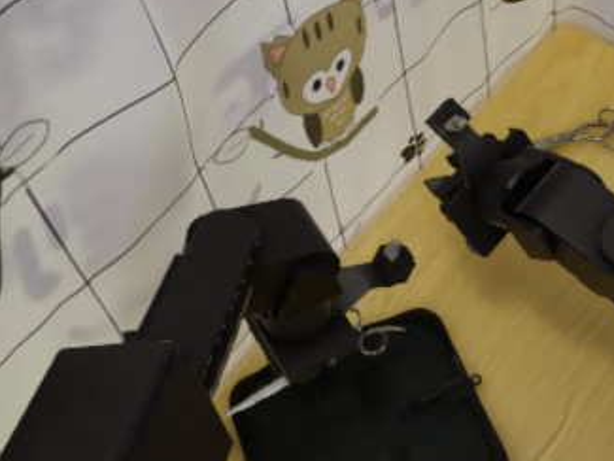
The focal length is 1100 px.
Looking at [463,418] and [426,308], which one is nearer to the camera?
[463,418]

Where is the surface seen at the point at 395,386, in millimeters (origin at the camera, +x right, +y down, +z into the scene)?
(82, 143, 1024)

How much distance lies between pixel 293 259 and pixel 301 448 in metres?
0.28

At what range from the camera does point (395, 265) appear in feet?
2.94

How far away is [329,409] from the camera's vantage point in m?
1.02

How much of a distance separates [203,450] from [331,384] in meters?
0.38

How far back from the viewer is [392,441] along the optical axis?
3.266ft

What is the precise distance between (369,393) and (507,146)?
261 millimetres

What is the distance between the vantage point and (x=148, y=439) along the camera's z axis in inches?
24.07

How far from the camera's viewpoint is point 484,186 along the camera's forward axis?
0.93 metres

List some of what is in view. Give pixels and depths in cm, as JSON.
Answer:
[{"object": "silver scissors", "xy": [556, 138], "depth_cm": 113.9}]

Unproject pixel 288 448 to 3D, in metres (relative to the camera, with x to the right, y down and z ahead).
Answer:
(-0.016, 0.195, 1.010)

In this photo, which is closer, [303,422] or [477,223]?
[477,223]

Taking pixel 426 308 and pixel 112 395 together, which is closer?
pixel 112 395

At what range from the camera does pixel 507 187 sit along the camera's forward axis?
2.930 feet

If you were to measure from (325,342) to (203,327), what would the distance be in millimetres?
186

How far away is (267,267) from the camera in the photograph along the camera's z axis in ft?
2.55

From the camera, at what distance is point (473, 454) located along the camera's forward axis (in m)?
0.97
